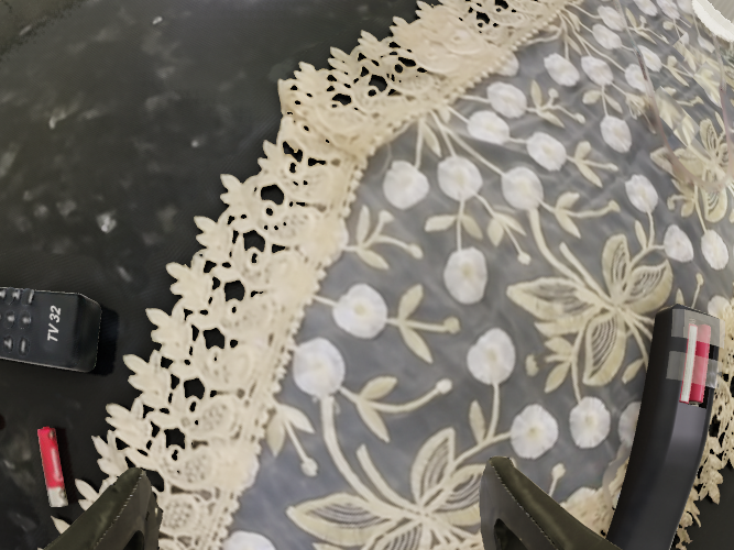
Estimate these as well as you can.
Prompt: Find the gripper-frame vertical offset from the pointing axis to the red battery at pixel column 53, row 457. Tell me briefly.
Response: It's 97 millimeters down in the gripper's frame.

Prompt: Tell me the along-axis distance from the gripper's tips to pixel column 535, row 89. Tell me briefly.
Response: I'd say 223 millimeters.

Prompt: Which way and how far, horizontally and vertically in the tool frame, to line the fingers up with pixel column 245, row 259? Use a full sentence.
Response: It's 33 millimeters left and 19 millimeters down in the gripper's frame.

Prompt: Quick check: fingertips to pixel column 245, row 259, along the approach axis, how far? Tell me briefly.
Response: 154 millimeters in the pointing direction.

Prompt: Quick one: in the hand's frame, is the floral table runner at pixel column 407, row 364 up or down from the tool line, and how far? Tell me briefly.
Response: It's 56 millimeters down in the gripper's frame.

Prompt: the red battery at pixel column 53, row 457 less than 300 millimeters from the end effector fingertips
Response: yes

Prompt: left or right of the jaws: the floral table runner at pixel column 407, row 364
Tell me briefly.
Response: right

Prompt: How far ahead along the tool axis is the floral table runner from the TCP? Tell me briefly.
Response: 110 millimeters along the approach axis.

